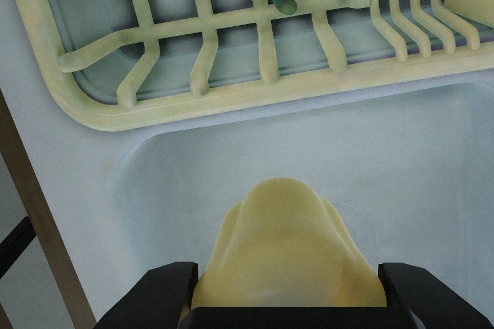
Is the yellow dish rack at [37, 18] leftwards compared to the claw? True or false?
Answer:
true
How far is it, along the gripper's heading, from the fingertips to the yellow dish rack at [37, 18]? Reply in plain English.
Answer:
Ignoring sideways offset, the yellow dish rack at [37, 18] is ahead of the fingertips along the approach axis by 0.052 meters.
